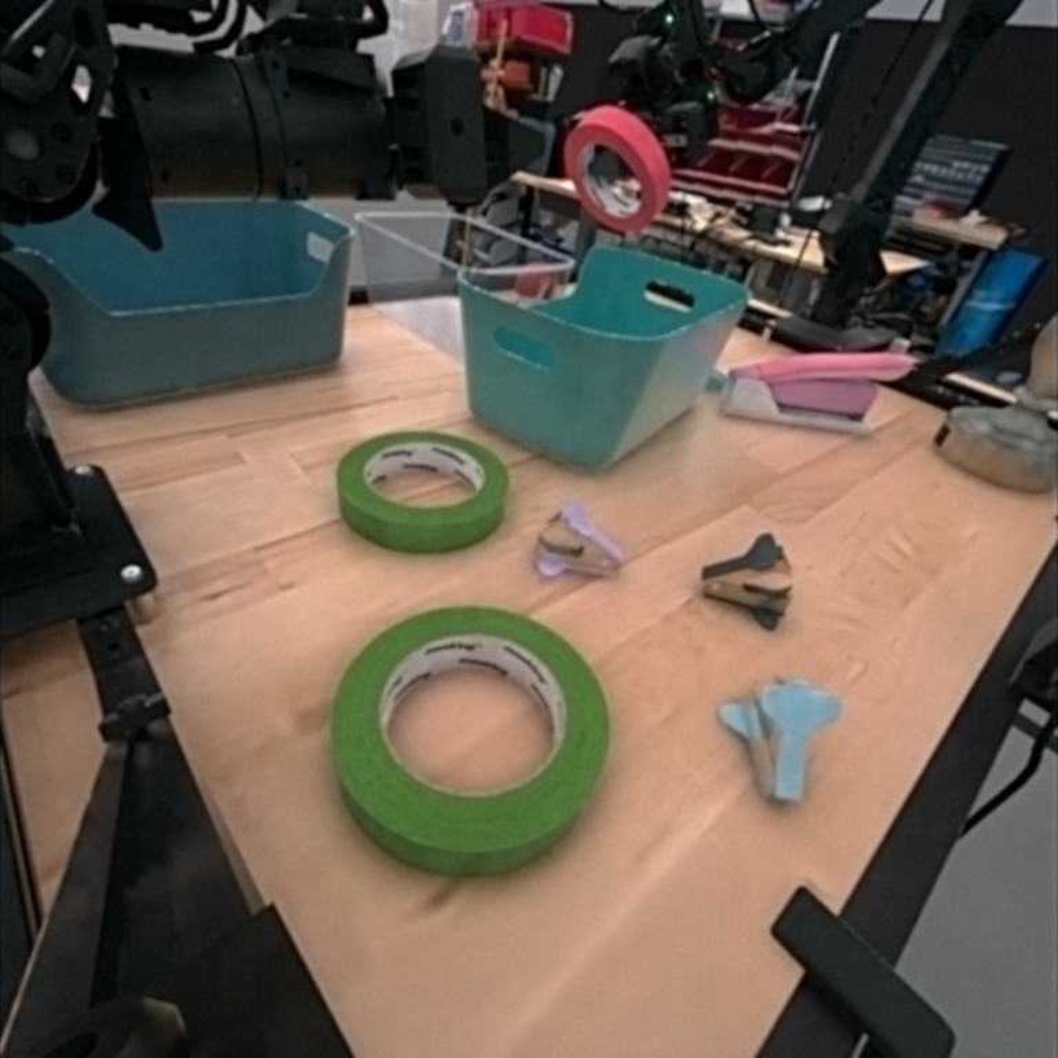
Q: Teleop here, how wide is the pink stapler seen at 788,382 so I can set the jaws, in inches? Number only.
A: 3.1
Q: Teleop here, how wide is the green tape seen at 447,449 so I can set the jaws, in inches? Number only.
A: 4.4
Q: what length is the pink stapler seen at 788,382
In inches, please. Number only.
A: 6.2
